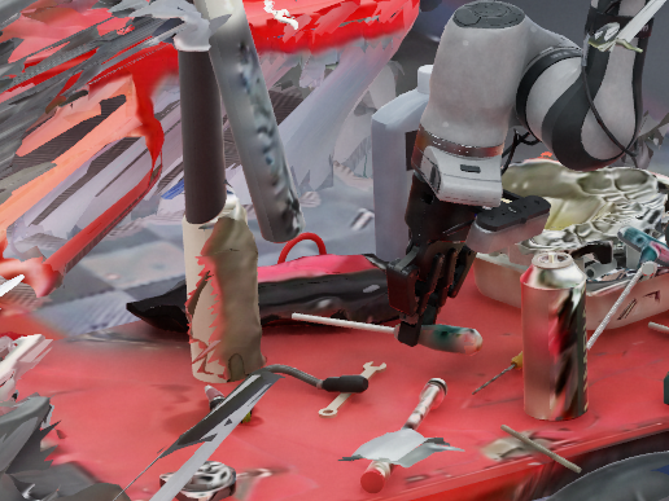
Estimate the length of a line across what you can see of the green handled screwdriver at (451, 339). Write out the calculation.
True size ≈ 6.8 cm
Edges: (420, 334), (482, 344)
Apparent size = √((482 - 420)² + (344 - 334)²) = 63 px
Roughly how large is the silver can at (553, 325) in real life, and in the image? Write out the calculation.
True size ≈ 15.7 cm
Edges: (553, 269), (555, 421)
Apparent size = √((555 - 553)² + (421 - 269)²) = 152 px
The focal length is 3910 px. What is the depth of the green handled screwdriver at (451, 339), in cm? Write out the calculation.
Distance from the camera = focal length × true size / apparent size = 3910 × 6.8 / 63 = 422.0 cm
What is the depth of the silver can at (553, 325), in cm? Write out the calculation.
Distance from the camera = focal length × true size / apparent size = 3910 × 15.7 / 152 = 403.9 cm
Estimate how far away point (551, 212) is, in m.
4.28
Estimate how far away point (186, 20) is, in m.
3.44
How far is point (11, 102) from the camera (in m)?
3.53
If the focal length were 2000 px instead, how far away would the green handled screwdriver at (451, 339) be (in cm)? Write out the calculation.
Distance from the camera = focal length × true size / apparent size = 2000 × 6.8 / 63 = 215.9 cm
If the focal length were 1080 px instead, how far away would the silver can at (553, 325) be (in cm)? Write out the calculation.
Distance from the camera = focal length × true size / apparent size = 1080 × 15.7 / 152 = 111.6 cm
